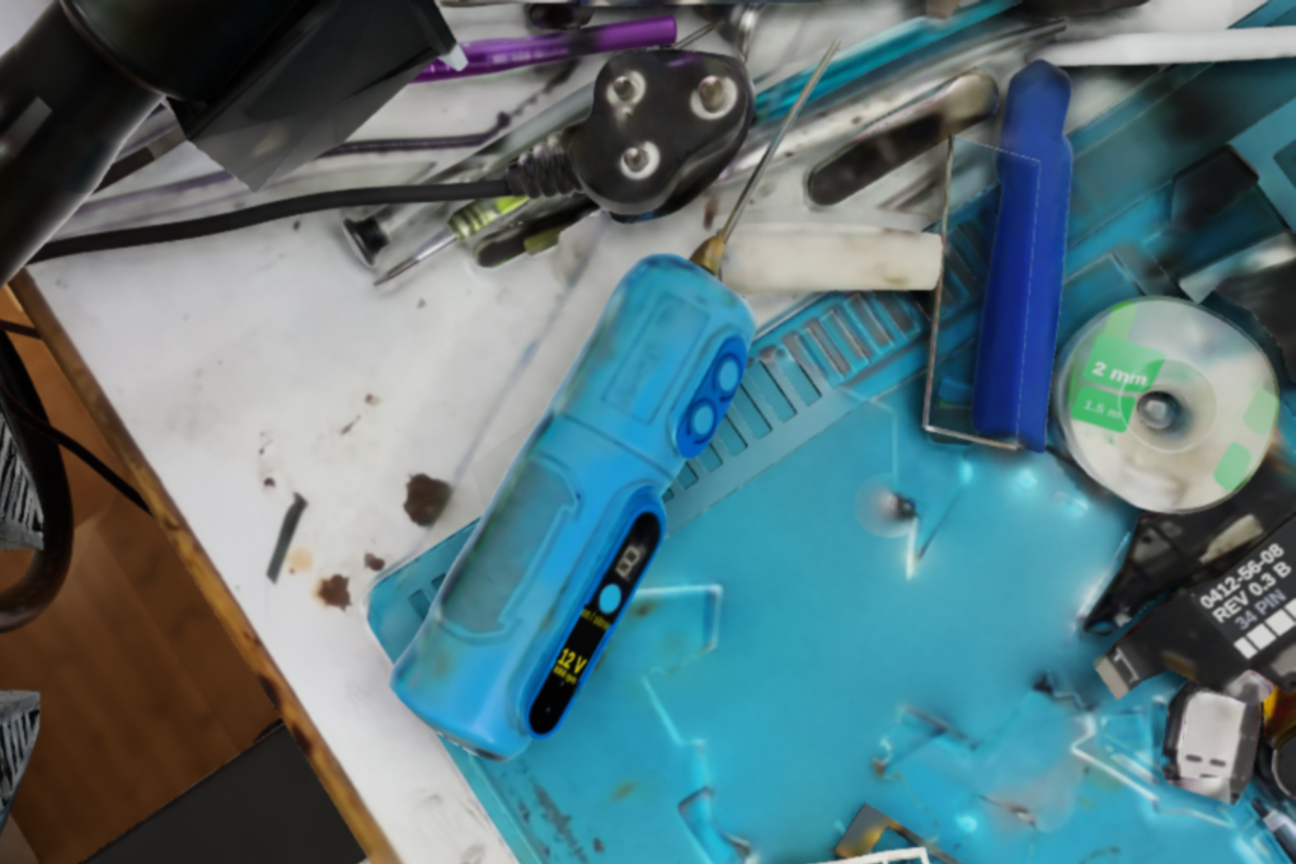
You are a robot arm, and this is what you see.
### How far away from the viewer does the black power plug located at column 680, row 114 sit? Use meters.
0.325 meters

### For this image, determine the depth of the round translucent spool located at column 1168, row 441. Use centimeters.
32.3 centimeters

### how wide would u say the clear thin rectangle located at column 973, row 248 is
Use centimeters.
2.1 centimeters

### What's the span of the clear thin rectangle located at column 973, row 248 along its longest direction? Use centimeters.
7.1 centimeters

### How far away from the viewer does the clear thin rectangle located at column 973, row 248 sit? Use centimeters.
32.9 centimeters

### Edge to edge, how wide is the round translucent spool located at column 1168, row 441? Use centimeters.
5.2 centimeters

